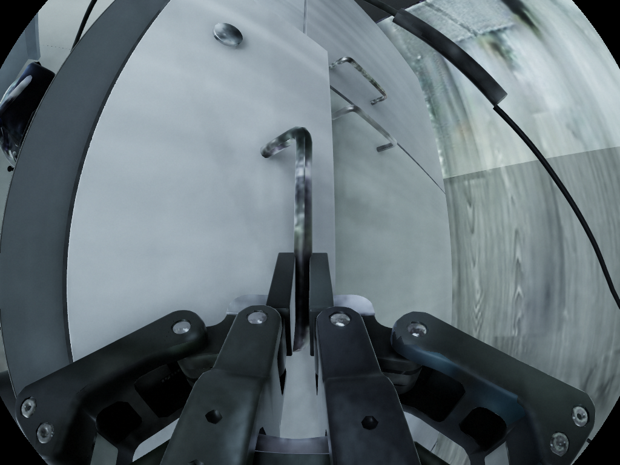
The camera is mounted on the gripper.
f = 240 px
### Give me the depth of the spot at pixel [382, 295]. Answer in inches. Tell me briefly.
I'd say 10.8 inches.

### depth check: the spot at pixel [545, 315] beyond the spot at pixel [331, 275]?
Yes

### distance from camera to the spot at pixel [544, 233], in inches? Tell me briefly.
The depth is 18.0 inches.

### how far away is the spot at pixel [496, 54] from the camera in this shot
Answer in inches. Tell me briefly.
Depth: 21.2 inches.

### the camera and the spot at pixel [244, 276] less than 9 inches apart?
Yes

